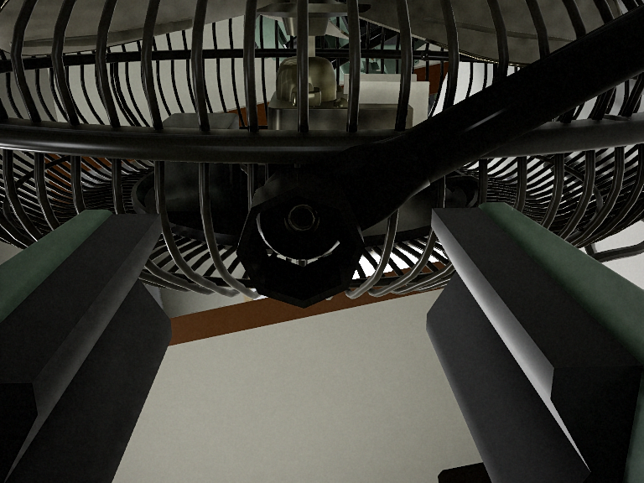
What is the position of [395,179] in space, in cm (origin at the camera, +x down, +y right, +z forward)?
(-1.2, 1.4, 11.6)

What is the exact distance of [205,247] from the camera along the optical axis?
215 millimetres

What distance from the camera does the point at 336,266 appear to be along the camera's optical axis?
11.7 cm

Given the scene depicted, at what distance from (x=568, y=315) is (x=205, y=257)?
0.158 metres

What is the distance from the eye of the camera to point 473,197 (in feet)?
0.848

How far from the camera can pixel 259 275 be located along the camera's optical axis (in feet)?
0.357

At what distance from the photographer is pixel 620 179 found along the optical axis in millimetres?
147

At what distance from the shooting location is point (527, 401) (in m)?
0.068

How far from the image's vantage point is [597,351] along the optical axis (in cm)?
5.4

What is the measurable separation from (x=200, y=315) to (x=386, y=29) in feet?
5.277

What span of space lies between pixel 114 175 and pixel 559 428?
3.98 inches

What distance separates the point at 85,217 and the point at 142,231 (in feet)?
0.033

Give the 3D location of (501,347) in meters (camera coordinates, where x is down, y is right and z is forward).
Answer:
(0.013, 0.023, 0.078)

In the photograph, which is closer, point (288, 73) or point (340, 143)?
point (340, 143)

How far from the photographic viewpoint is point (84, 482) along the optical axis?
0.208 ft

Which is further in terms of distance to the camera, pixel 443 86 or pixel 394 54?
pixel 443 86

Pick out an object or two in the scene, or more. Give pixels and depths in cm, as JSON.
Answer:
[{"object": "black tube stand", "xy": [501, 122], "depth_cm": 11.2}]

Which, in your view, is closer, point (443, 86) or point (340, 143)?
point (340, 143)
